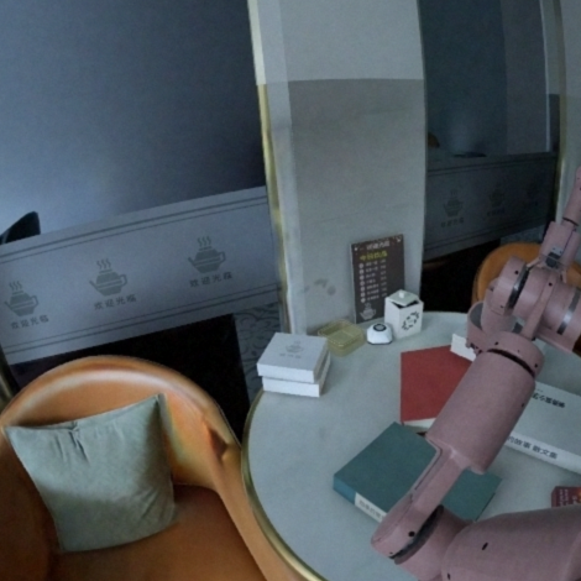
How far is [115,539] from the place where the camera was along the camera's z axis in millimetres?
727

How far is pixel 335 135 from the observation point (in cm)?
79.3

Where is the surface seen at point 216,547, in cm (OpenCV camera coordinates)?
(-16.2, 59.3, 75.0)

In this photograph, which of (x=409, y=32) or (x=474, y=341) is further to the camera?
(x=409, y=32)

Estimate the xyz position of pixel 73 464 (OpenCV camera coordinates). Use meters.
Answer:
(-0.476, 0.396, 0.714)

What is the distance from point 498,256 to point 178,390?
1054mm

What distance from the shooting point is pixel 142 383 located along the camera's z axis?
0.825 metres

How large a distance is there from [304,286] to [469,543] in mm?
757

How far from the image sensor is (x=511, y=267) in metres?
0.338

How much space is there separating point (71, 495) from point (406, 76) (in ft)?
4.087

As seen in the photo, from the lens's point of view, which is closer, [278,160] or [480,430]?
[480,430]

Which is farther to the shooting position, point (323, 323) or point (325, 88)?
point (323, 323)

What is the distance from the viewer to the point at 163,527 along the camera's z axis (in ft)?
2.581

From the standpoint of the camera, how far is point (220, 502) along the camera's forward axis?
879mm

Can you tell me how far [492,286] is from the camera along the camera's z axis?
39.9 centimetres

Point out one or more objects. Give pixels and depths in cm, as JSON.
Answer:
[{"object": "translucent yellow container", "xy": [343, 340], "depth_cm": 92.3}, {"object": "white square jar", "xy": [402, 319], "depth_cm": 89.4}, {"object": "white box", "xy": [289, 360], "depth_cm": 78.2}, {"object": "pale green cushion", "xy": [131, 496], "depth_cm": 75.4}]

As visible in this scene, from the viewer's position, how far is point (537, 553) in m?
0.116

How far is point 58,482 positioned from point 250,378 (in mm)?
1284
